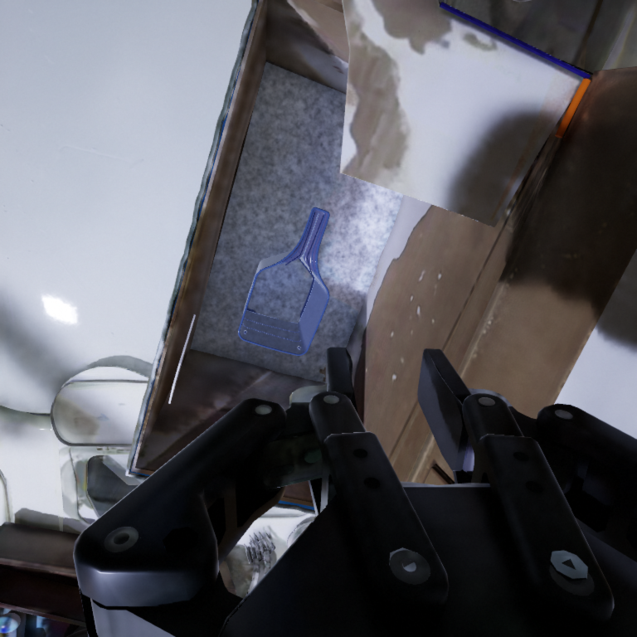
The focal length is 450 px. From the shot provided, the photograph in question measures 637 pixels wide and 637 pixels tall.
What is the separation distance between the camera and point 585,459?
0.401 ft

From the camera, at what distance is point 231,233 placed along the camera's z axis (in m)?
0.420

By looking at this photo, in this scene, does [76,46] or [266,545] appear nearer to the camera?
[76,46]

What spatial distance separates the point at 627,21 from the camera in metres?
0.304

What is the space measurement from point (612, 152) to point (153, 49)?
39.3cm

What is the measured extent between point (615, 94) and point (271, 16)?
184 mm

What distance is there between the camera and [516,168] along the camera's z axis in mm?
211

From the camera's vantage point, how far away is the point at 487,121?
0.202 m

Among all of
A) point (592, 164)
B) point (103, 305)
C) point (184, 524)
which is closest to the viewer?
point (184, 524)

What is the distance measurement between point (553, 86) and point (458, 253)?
108 mm

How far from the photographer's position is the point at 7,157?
1.383ft

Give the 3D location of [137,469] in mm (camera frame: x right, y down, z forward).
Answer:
(-109, 91, 272)

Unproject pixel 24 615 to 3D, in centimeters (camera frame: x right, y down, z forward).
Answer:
(-37.3, 37.7, 57.1)

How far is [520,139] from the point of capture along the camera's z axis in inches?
8.14

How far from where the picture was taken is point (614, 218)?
18.2cm

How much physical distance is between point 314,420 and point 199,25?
42.7 centimetres

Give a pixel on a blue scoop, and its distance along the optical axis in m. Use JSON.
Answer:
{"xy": [315, 301], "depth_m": 0.424}

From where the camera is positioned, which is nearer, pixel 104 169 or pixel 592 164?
pixel 592 164
